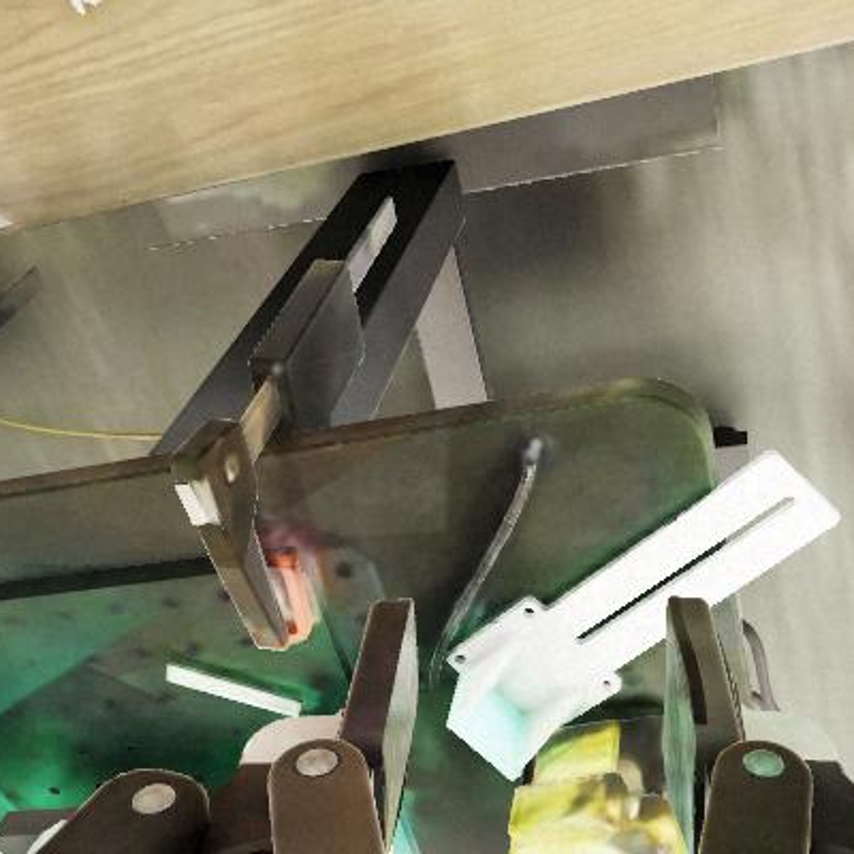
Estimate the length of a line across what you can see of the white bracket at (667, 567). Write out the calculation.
True span ~ 17.4 cm
Edges: (459, 734), (793, 467)
Apparent span = sqrt((793 - 459)**2 + (734 - 467)**2) = 428 px
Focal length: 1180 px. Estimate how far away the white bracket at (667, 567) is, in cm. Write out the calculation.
Depth = focal length * true span / apparent span = 1180 * 17.4 / 428 = 48.0 cm
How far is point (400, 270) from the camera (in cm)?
92.5
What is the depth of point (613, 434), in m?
0.445
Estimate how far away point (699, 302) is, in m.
1.281
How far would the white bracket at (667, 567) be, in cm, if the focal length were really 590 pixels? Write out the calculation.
Depth = focal length * true span / apparent span = 590 * 17.4 / 428 = 24.0 cm
